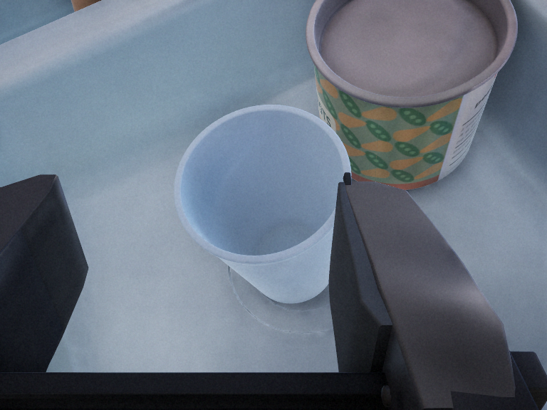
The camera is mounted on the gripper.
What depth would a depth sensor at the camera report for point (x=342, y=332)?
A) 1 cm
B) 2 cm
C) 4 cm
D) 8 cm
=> D
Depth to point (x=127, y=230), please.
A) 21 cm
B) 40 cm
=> A
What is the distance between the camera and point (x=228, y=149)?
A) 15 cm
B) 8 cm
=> A
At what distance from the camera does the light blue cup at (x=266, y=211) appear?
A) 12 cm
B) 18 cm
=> B
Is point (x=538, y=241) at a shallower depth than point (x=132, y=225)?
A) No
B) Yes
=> B
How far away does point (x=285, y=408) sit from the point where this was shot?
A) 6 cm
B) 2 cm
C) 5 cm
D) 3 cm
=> A
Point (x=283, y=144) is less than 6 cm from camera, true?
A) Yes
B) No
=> B
